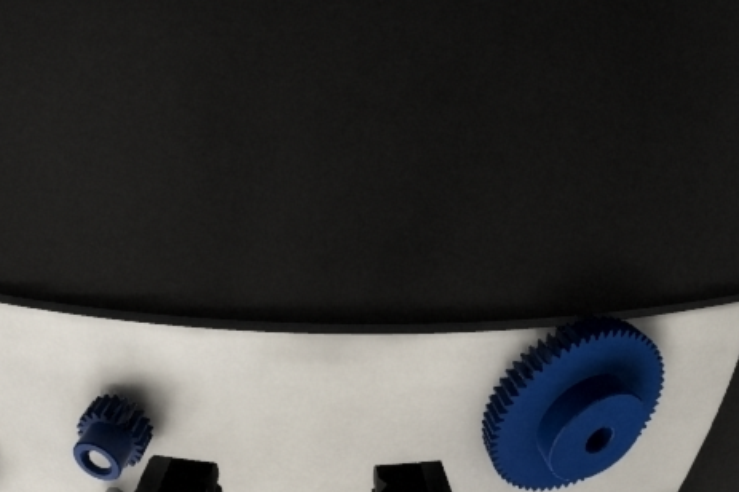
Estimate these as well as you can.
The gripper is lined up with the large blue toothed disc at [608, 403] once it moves 0.084 m right and 0.006 m up.
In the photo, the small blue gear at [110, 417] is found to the left of the gripper.
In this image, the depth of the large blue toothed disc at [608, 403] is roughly 0.098 m.
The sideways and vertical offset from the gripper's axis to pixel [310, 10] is 0.003 m right and 0.106 m up.
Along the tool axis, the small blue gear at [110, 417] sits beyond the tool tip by 0.022 m.
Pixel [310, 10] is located 0.112 m from the end effector's fingertips.
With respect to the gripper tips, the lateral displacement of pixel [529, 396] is 0.064 m right.
